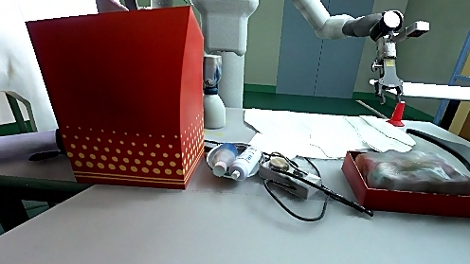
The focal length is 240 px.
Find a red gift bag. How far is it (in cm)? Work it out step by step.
Position in the image: (90, 62)
Endpoints: (112, 12), (126, 186)
Apparent span = sqrt((126 - 112)^2 + (186 - 12)^2) = 175 px
Physical span: about 27.9 cm
Depth = focal length * physical span / apparent span = 240 * 27.9 / 175 = 38.3 cm
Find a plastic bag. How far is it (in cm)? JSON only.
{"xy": [378, 165], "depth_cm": 44.5}
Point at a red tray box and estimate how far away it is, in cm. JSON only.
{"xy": [450, 202], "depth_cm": 41.0}
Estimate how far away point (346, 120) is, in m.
0.925
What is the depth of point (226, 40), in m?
0.933
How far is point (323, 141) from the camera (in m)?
0.683
